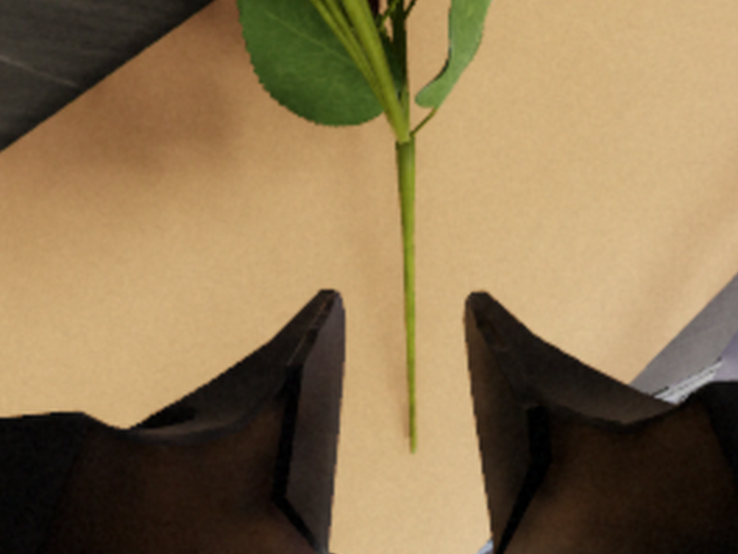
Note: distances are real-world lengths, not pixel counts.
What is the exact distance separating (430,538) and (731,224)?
0.371 meters

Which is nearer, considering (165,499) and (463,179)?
(165,499)

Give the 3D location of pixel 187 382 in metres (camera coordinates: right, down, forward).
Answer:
(-0.065, 0.038, 0.222)

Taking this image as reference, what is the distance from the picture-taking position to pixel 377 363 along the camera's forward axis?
28.9 cm

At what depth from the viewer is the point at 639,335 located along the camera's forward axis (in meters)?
0.513

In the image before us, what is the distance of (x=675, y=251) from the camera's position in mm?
450

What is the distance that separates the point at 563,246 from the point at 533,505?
264 millimetres

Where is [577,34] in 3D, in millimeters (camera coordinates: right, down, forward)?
(89, -102, 235)

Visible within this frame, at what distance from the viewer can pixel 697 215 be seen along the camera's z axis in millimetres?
435

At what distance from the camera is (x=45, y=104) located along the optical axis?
0.475 ft

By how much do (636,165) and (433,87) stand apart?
237 millimetres

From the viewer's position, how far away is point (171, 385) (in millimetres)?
218

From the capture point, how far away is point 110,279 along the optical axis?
179 millimetres

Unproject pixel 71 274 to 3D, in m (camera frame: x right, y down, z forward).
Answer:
(-0.082, -0.002, 0.171)

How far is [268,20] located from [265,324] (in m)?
0.130

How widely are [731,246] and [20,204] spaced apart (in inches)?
22.61

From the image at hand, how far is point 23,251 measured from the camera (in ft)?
0.525

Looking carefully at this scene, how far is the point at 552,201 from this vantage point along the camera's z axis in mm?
299

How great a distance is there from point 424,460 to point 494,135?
0.761ft
